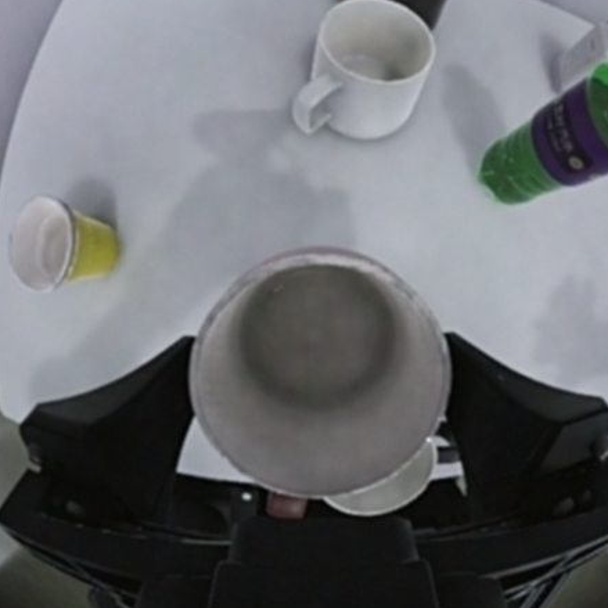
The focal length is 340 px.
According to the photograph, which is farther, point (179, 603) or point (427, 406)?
point (427, 406)

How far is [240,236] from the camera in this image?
27.6cm

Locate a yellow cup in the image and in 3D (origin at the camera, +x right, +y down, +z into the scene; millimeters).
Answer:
[33, 263], at (-225, -23, 217)

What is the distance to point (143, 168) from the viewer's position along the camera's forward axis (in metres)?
0.271

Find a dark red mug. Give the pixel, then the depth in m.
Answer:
(276, 352), 0.180 m

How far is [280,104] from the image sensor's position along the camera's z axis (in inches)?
10.34

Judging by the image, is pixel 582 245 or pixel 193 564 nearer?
pixel 193 564

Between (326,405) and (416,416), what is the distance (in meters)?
0.072

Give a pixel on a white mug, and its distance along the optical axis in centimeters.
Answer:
[380, 90], 18.3 centimeters

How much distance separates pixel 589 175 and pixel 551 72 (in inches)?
9.58

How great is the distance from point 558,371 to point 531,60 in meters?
0.351

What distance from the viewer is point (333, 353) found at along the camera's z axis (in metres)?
0.179

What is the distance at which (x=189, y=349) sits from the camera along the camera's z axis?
0.367ft

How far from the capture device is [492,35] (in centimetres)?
24.6

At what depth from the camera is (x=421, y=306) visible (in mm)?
92

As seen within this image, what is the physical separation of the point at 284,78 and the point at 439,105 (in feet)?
0.493

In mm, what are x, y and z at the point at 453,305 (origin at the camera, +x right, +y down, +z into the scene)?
(132, 4, 278)

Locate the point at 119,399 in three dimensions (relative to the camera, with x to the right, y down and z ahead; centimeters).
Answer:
(-4.6, 2.6, 7.5)

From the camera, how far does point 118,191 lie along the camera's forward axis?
27.4 cm

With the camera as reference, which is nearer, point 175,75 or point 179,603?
point 179,603
